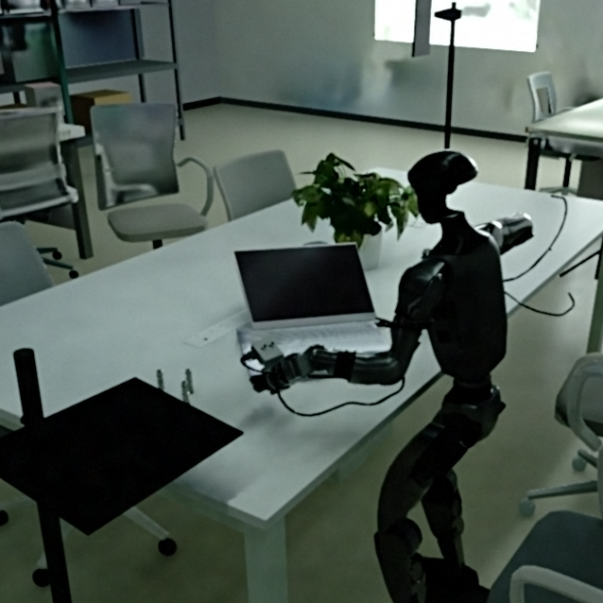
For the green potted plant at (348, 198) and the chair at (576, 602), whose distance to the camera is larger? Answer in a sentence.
Of the green potted plant at (348, 198) and the chair at (576, 602), the camera is farther from the green potted plant.

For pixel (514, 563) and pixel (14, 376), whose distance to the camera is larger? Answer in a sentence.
Of pixel (514, 563) and pixel (14, 376), the camera is farther from pixel (14, 376).

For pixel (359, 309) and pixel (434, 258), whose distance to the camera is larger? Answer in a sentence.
Of pixel (359, 309) and pixel (434, 258), the camera is farther from pixel (359, 309).

